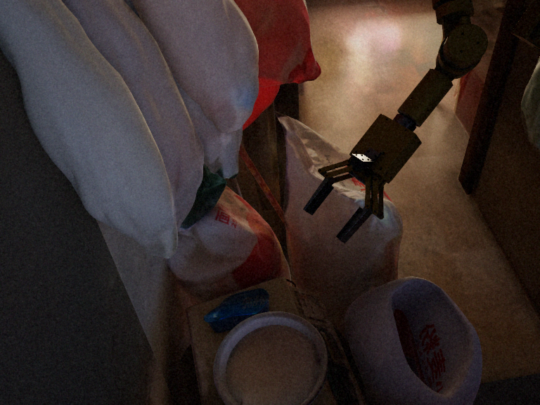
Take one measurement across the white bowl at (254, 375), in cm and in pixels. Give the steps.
Real span: about 20.4 cm
Edges: (215, 358), (328, 358)
Span in pixels = 328 - 215 = 113 px
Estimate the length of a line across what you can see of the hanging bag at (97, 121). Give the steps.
Real span: about 11.5 cm
Edges: (45, 151), (135, 100)
Span in pixels = sqrt((135 - 45)^2 + (151 - 100)^2) = 103 px
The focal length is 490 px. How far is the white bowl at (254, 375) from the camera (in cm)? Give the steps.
Distance from the camera = focal length * real span / span in pixels = 490 * 20.4 / 113 = 88.5 cm
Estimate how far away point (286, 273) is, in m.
1.347
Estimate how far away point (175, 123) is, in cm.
69.7
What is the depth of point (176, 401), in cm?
100.9
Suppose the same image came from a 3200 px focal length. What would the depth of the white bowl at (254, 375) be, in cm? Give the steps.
Distance from the camera = focal length * real span / span in pixels = 3200 * 20.4 / 113 = 577.7 cm
